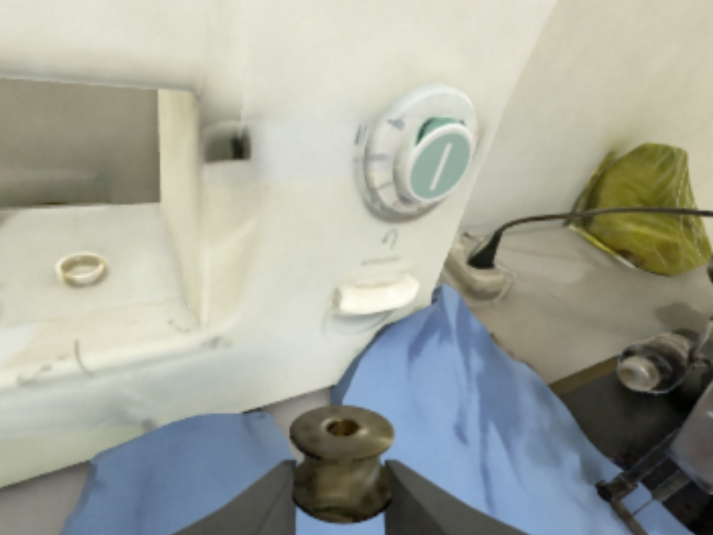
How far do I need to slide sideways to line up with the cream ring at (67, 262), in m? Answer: Left 0.150 m.
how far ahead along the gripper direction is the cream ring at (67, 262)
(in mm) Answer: ~143 mm.
